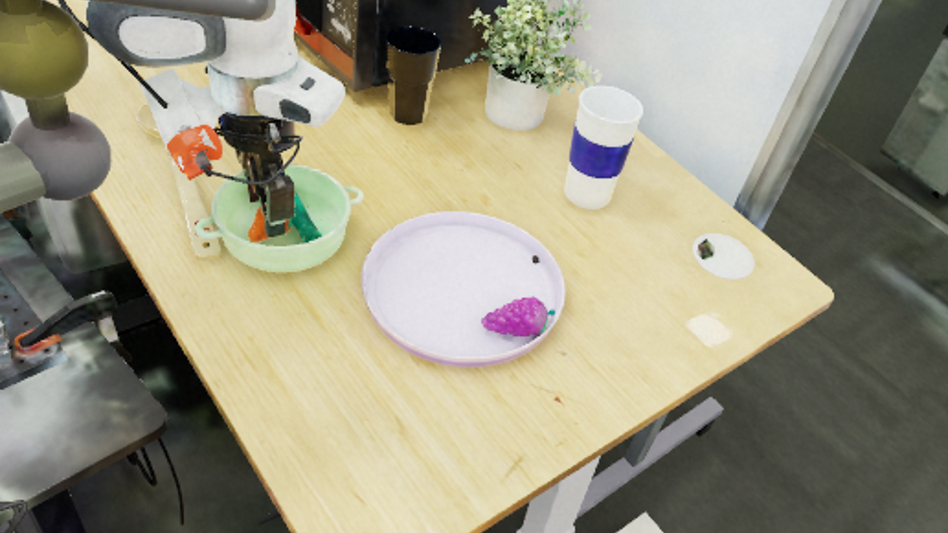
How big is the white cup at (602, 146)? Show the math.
Physical size ≈ 17.3 cm
Edges: (591, 209), (614, 88)
Size in pixels = √((614 - 591)² + (209 - 88)²) = 123 px
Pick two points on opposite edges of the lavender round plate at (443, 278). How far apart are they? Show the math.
Physical size ≈ 24.8 cm
Edges: (362, 289), (564, 289)
Size in pixels = 564 - 362 = 202 px
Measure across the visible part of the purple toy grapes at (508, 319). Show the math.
Physical size ≈ 8.6 cm
Edges: (483, 325), (554, 311)
Size in pixels = √((554 - 483)² + (325 - 311)²) = 72 px
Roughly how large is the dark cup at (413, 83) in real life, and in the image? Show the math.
Physical size ≈ 14.3 cm
Edges: (413, 25), (413, 124)
Size in pixels = 124 - 25 = 99 px
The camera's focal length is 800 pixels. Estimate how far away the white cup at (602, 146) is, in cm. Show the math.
Distance from the camera = focal length × physical size / size in pixels = 800 × 17.3 / 123 = 112.5 cm
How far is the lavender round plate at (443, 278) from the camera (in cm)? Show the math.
Distance from the camera = focal length × physical size / size in pixels = 800 × 24.8 / 202 = 98.2 cm
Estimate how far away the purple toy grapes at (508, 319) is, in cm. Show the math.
Distance from the camera = focal length × physical size / size in pixels = 800 × 8.6 / 72 = 95.6 cm
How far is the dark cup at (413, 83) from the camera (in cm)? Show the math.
Distance from the camera = focal length × physical size / size in pixels = 800 × 14.3 / 99 = 115.6 cm
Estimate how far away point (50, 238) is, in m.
1.951
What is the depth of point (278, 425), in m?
0.809
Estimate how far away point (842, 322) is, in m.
2.338
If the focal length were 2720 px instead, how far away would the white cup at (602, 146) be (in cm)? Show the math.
Distance from the camera = focal length × physical size / size in pixels = 2720 × 17.3 / 123 = 382.6 cm
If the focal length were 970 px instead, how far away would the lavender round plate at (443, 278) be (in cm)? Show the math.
Distance from the camera = focal length × physical size / size in pixels = 970 × 24.8 / 202 = 119.1 cm
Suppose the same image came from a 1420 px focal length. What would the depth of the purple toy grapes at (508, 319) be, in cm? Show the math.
Distance from the camera = focal length × physical size / size in pixels = 1420 × 8.6 / 72 = 169.6 cm
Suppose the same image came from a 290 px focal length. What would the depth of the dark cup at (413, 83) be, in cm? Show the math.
Distance from the camera = focal length × physical size / size in pixels = 290 × 14.3 / 99 = 41.9 cm
